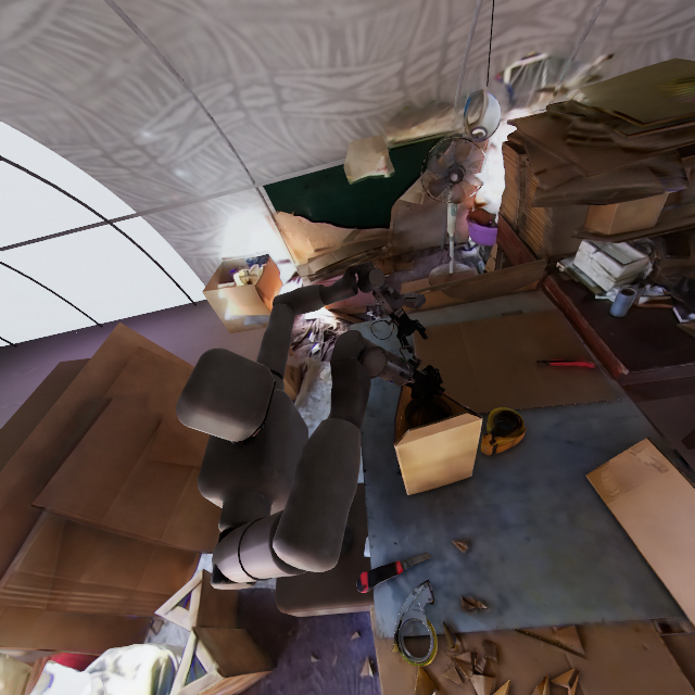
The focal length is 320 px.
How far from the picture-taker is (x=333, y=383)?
57.2 cm

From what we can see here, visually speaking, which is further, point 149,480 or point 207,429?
point 149,480

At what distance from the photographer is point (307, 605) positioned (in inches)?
50.86

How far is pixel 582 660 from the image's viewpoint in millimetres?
713

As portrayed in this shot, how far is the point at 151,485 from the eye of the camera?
1.751 meters

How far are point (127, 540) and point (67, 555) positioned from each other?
0.229m

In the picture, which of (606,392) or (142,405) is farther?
(142,405)

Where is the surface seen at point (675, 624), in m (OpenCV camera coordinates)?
(0.751, 0.634, 0.733)

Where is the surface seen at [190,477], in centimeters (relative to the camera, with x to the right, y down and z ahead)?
(-91.9, 76.0, 187.9)

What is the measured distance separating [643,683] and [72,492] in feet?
7.050

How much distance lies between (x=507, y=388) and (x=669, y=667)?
0.752 meters

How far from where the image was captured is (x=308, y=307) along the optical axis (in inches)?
42.74

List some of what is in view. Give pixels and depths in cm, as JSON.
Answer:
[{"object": "flat cardboard sheets", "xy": [634, 659], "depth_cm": 70.0}, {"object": "brown cardboard box", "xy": [428, 430], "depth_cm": 72.1}]

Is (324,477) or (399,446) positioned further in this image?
(399,446)

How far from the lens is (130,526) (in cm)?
161.4

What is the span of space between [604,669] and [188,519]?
1.803 m

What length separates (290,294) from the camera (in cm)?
109.6

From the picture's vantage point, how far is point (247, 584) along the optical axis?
58.3 cm
